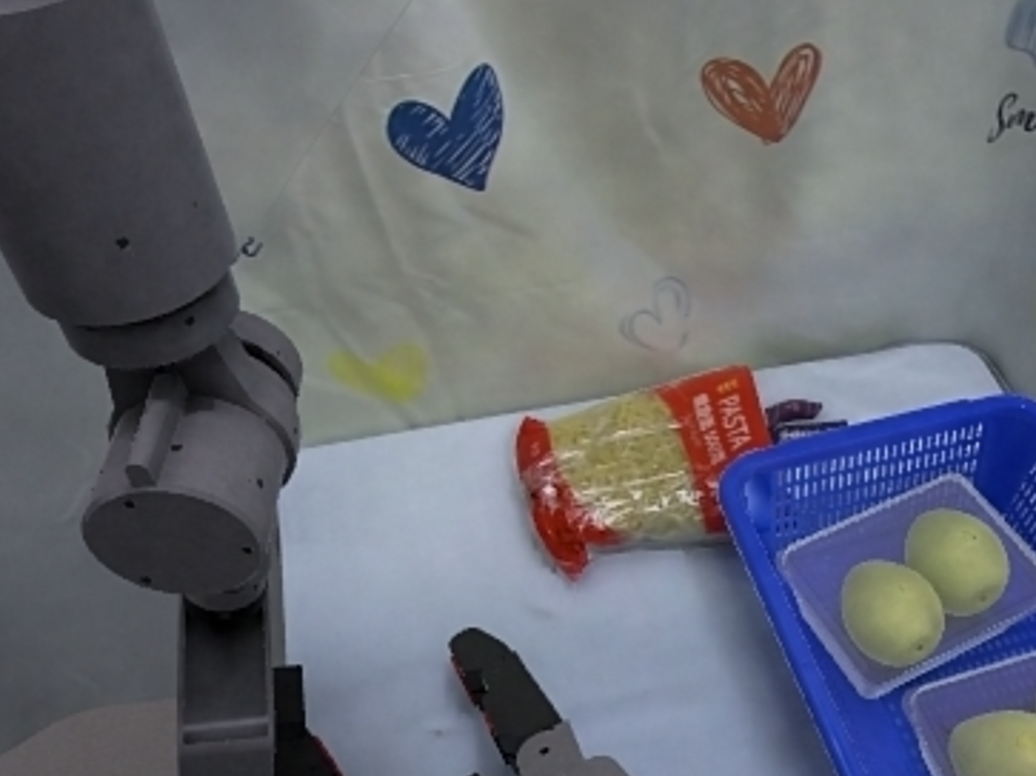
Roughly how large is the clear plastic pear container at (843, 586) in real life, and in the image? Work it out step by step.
True size ≈ 16.3 cm
Opposite edges: (813, 631), (1012, 527)
Apparent size = √((1012 − 813)² + (631 − 527)²) = 225 px
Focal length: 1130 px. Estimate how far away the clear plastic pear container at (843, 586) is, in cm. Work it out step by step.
Distance from the camera = focal length × true size / apparent size = 1130 × 16.3 / 225 = 81.9 cm
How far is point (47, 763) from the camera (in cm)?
155.8
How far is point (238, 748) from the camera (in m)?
0.56
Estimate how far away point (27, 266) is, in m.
0.36
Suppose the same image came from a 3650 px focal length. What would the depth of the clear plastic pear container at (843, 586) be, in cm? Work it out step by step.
Distance from the camera = focal length × true size / apparent size = 3650 × 16.3 / 225 = 264.4 cm
